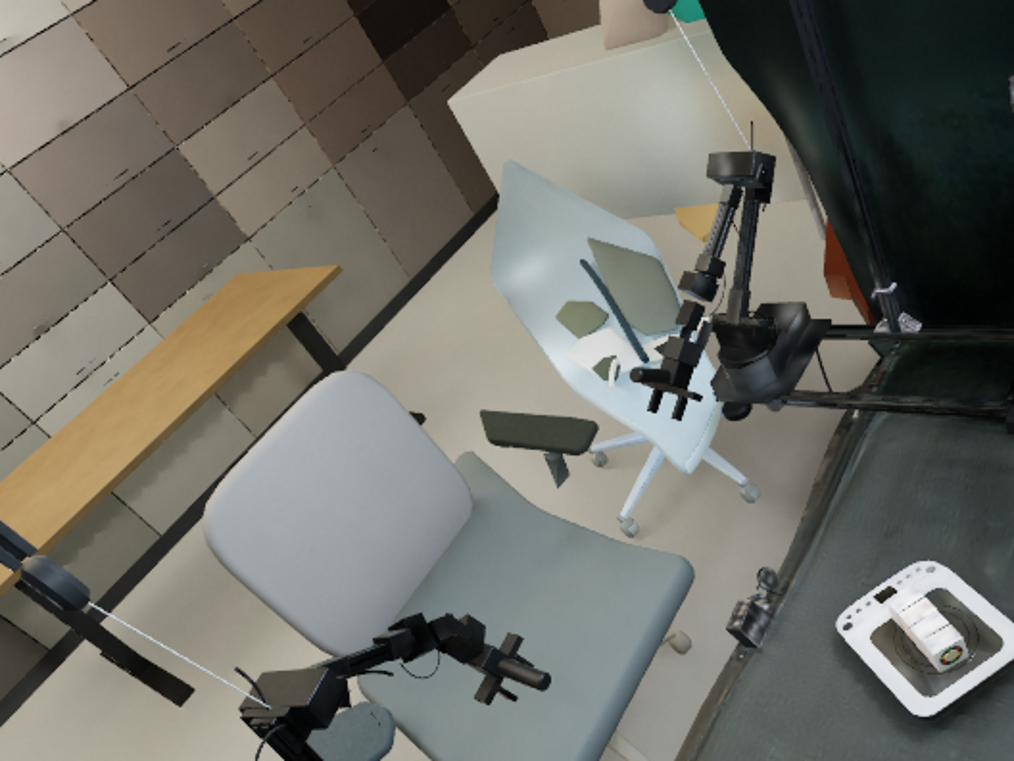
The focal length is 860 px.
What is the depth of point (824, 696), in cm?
104.9
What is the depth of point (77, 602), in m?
0.608
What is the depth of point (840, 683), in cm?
105.3
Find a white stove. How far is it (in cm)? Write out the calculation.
Position in the image: (938, 583)
Endpoints: (881, 681), (979, 594)
Apparent size = sqrt((979 - 881)^2 + (681 - 594)^2) = 131 px
Actual size ≈ 15.8 cm
Distance = focal length * actual size / apparent size = 860 * 15.8 / 131 = 103.7 cm
